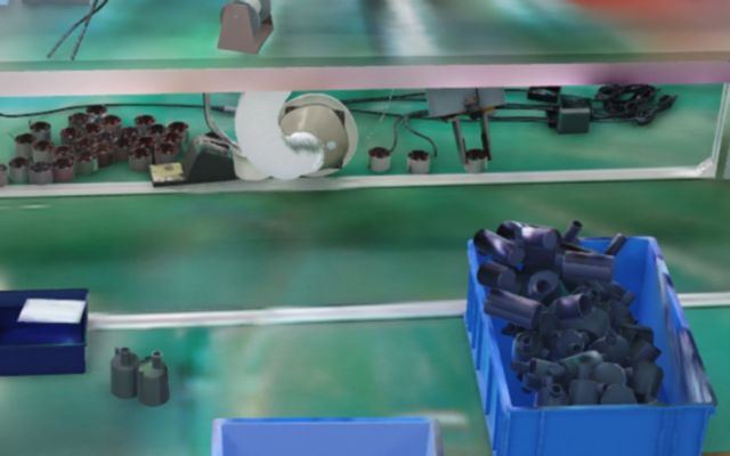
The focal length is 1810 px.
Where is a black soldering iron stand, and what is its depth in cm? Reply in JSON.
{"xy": [204, 152], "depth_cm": 358.8}
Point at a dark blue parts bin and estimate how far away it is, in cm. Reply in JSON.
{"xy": [62, 353], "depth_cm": 307.5}
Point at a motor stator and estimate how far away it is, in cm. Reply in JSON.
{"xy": [478, 157], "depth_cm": 359.5}
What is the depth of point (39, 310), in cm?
313.6
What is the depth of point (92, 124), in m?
3.737
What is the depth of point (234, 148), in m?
3.648
